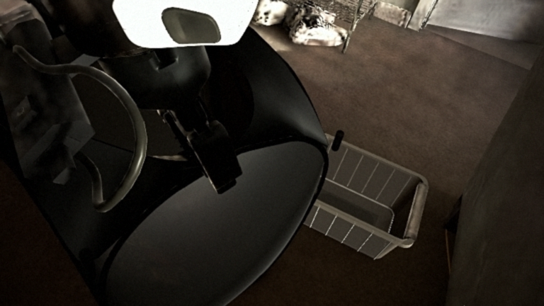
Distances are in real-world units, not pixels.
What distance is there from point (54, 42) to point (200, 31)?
0.113m

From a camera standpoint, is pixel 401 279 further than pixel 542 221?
Yes

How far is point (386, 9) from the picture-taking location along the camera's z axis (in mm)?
1833

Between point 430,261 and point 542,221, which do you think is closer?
point 542,221

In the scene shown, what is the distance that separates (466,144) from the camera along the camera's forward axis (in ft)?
4.336

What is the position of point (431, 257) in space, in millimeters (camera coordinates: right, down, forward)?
(449, 293, 992)

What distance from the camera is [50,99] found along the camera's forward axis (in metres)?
0.196

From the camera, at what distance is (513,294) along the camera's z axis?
1.489 ft

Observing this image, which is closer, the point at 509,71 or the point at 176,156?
the point at 176,156

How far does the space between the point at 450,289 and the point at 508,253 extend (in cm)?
30.8

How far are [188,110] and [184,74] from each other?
1.25 inches

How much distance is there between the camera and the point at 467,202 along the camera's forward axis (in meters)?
0.901

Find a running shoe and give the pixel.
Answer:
(312, 30)

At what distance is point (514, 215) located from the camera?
21.39 inches

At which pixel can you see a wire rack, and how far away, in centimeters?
(348, 35), 153.7 centimeters

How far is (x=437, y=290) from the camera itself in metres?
0.931

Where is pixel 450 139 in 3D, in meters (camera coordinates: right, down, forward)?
(0.670, -0.052, 1.327)

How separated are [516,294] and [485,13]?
1833 millimetres

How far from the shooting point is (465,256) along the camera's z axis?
74.9 centimetres
